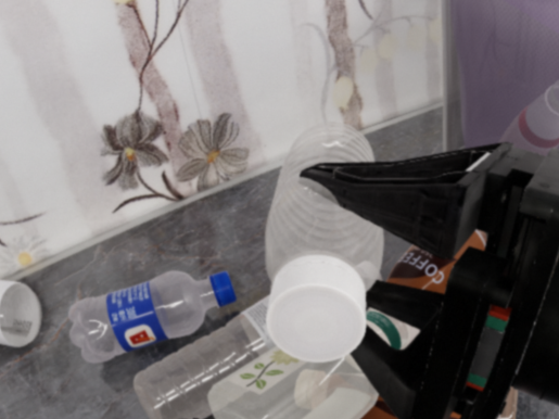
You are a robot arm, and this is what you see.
As the crow flies, pixel <321, 118> to the clear plastic bottle located at <350, 236> is fifty-one centimetres.
As the crow flies, pixel <397, 173> to pixel <102, 112> is forty-three centimetres.
As the crow flies, pixel <428, 173> to pixel <264, 373> is fifteen centimetres.
As the crow flies, pixel <147, 43> to pixel <84, 21> is eight centimetres.
The image puts pixel <397, 173> at a depth of seventeen centimetres.
Between pixel <147, 43> and the clear plastic bottle located at <350, 236>, the one closer to the camera is the clear plastic bottle located at <350, 236>.
Between pixel <321, 118> and pixel <102, 112>, the one more in the foreground is pixel <102, 112>.
The camera depth at pixel <264, 373> is twenty-five centimetres.
